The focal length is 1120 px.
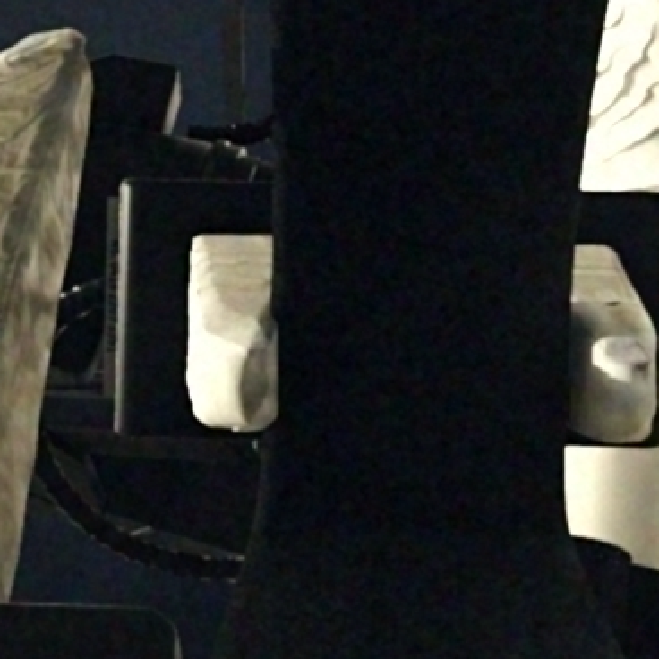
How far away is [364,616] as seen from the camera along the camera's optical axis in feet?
0.444

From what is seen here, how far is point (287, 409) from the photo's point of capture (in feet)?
0.450

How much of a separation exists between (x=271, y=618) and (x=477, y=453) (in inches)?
1.23

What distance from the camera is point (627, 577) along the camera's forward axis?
0.618 metres

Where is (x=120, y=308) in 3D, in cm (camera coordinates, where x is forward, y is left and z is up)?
(20.0, 3.7, 0.4)

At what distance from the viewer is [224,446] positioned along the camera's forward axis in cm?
38.0

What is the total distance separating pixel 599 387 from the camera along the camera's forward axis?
126 mm

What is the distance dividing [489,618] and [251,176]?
169mm

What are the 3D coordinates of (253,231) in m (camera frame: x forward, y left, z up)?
(0.198, 0.014, 0.017)

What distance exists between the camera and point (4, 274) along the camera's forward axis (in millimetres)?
89

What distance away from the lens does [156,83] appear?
30.4 centimetres

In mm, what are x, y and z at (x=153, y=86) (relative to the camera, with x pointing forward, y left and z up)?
(303, 49, 67)

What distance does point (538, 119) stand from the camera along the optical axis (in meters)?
0.121

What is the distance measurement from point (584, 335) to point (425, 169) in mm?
28

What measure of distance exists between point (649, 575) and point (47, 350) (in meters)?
0.568

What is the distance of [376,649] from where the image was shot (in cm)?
13.2
